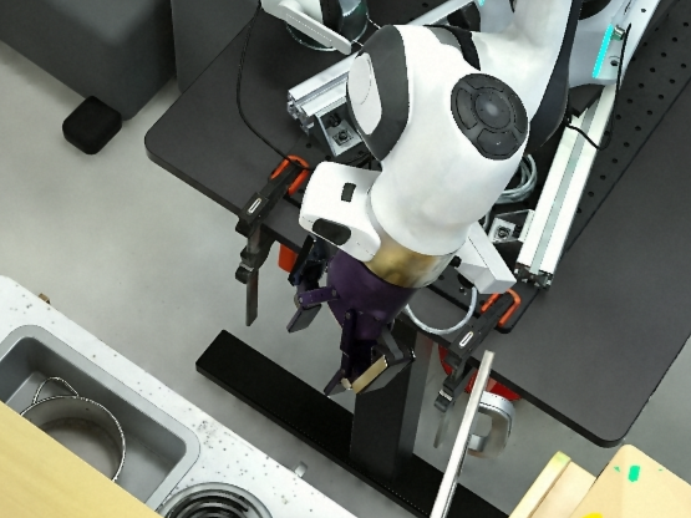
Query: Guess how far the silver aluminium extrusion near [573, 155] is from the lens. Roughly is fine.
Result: 1.9 m
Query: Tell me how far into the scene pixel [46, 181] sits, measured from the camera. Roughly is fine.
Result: 2.7 m
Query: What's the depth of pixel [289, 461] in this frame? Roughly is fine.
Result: 2.5 m
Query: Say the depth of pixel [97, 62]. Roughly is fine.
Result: 2.6 m
